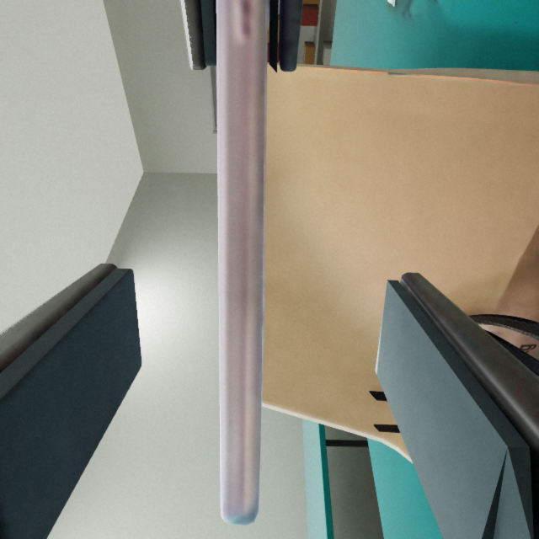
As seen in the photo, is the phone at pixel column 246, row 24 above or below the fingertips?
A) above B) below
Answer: A)
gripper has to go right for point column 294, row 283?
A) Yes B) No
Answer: A)
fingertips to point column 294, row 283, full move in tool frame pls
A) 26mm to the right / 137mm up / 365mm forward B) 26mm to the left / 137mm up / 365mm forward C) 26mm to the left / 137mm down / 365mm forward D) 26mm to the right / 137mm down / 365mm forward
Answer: D)
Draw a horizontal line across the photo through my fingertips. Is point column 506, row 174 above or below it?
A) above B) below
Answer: A)
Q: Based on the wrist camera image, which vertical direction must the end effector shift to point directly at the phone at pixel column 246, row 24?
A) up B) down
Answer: A)
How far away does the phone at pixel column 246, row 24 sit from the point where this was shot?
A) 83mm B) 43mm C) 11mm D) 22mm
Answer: A)
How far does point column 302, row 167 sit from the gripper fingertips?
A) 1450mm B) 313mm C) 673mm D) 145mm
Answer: B)
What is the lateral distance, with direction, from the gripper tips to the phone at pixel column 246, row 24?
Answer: 3mm to the left
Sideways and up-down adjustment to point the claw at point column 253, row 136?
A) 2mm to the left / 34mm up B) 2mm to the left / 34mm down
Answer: A)
